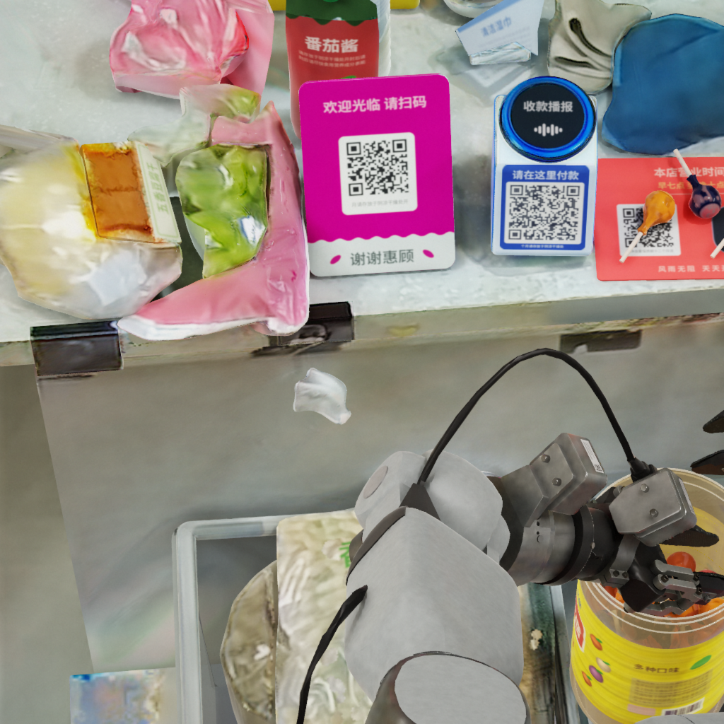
Tell me the distance from the viewpoint to the surface at 182,317.
[A] 2.19m
[B] 6.99m
[C] 3.91m
A

At what distance from the camera does the orange snack pack near 143,201 appear?
[A] 0.95m
[B] 1.45m
[C] 2.20m
[D] 0.63m
C

Roughly how far is the pink bag near 281,278 from the magenta qr code sign near 358,146 in the actual scene?
[A] 0.20m
[B] 0.12m
B

i need the depth for the magenta qr code sign near 358,146
[A] 1.37m
[B] 2.18m
B

Estimate the distance between the camera and the pink bag near 281,278.
[A] 3.54m
[B] 2.18m
B

Range to the green grapes near 191,166?
[A] 1.06m
[B] 0.52m
[C] 0.25m
[D] 2.20m
D

